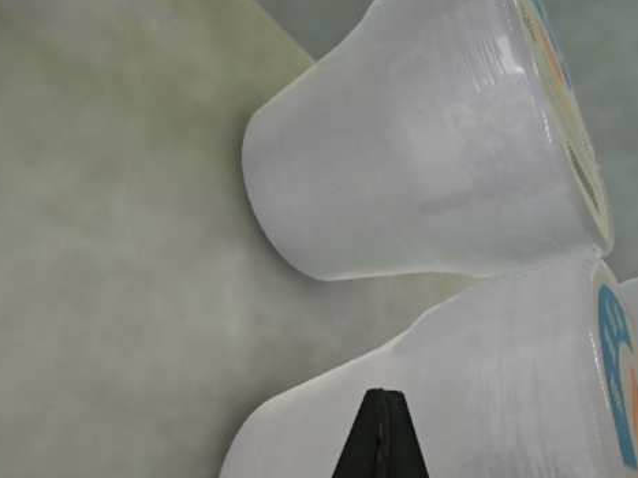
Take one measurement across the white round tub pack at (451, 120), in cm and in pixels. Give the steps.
True size ≈ 15.3 cm
Edge pixels: (245, 189), (572, 80)
Size in pixels = √((572 - 245)² + (189 - 80)²) = 345 px
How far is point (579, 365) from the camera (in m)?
0.125
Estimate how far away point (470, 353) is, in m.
0.143
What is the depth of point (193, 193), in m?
0.224
